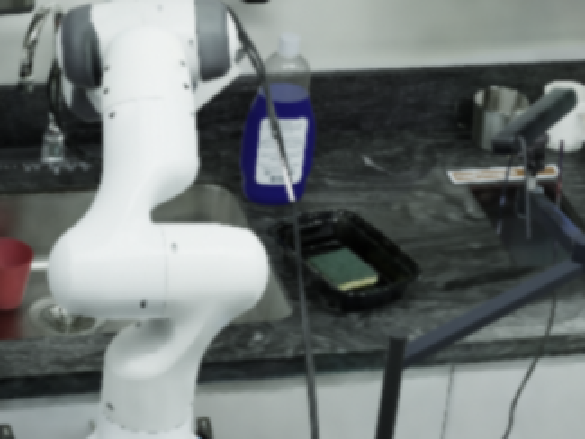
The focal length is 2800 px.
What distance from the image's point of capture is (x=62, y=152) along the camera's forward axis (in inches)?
165.57

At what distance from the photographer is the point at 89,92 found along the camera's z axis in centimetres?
377.6

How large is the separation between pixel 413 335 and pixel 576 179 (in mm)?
560

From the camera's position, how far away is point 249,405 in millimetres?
3887

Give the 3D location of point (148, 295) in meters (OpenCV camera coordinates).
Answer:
(-0.165, 0.088, 3.227)

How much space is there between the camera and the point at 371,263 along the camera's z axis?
406.0cm

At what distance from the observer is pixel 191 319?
325.9 cm

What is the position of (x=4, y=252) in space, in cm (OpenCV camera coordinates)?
(-42.5, 4.9, 416.3)

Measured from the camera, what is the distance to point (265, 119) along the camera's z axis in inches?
161.80

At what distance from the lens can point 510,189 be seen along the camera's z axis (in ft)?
14.188

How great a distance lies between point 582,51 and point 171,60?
130.5 cm

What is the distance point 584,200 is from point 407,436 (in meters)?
0.536

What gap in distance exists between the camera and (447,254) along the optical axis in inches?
162.11

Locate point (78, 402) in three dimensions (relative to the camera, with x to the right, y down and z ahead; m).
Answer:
(-0.290, 0.247, 3.805)

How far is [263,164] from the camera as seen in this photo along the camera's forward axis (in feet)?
13.614
